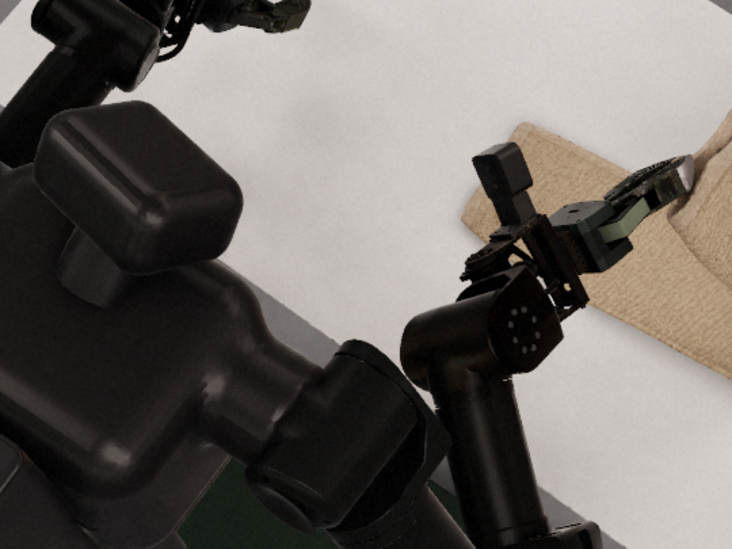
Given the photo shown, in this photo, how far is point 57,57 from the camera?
7.045ft

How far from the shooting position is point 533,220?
1.977 metres

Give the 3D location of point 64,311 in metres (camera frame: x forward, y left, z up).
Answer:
(1.651, 0.238, -0.029)

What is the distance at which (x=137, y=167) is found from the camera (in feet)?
5.196

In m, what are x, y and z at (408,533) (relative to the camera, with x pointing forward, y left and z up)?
(1.687, -0.034, -0.209)

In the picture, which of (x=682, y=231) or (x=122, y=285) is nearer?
(x=122, y=285)

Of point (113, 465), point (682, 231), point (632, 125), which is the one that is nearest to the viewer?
point (113, 465)

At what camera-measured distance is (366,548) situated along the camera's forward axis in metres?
1.682

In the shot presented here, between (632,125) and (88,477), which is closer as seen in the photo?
(88,477)

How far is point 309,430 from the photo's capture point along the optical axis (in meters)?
1.635

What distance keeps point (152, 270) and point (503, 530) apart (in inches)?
18.17

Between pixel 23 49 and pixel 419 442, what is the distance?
3.420ft

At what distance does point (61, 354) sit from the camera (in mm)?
1636

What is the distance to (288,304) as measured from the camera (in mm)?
2399

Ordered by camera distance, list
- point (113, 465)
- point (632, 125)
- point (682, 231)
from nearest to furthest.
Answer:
point (113, 465)
point (682, 231)
point (632, 125)

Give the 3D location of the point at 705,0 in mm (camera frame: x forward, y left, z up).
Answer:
(2485, -404, 326)

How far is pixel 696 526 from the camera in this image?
2.280 metres

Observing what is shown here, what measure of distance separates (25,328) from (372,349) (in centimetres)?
27.5

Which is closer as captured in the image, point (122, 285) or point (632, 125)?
point (122, 285)

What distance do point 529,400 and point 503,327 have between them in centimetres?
50.3

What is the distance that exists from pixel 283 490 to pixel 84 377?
0.585ft

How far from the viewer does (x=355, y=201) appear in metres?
2.434

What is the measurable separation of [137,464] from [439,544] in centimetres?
26.6
